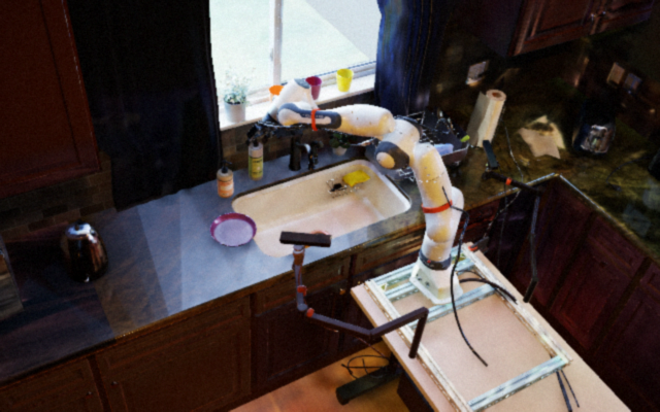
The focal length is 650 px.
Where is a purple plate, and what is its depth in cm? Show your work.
Position in the image: (238, 235)
Opposite edges: (210, 230), (256, 230)
Size in pixels = 256 - 210 = 46 px
Physical size ~ 18.6 cm
Depth = focal length * physical size / size in pixels = 650 * 18.6 / 46 = 262.8 cm
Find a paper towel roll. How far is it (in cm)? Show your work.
Position in the image: (494, 101)
Opposite edges: (474, 146), (494, 89)
Size in pixels = sqrt((494 - 474)**2 + (146 - 89)**2) = 60 px
Physical size ~ 29.3 cm
Depth = focal length * physical size / size in pixels = 650 * 29.3 / 60 = 317.4 cm
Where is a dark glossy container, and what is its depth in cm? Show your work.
Position in the image: (94, 256)
Opposite edges: (62, 256), (104, 244)
Size in pixels = sqrt((104 - 62)**2 + (256 - 244)**2) = 44 px
Physical size ~ 15.0 cm
Depth = focal length * physical size / size in pixels = 650 * 15.0 / 44 = 221.6 cm
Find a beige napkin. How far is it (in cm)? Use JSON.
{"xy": [542, 142], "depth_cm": 323.4}
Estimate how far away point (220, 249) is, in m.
2.57
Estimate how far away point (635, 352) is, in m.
3.01
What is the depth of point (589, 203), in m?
2.97
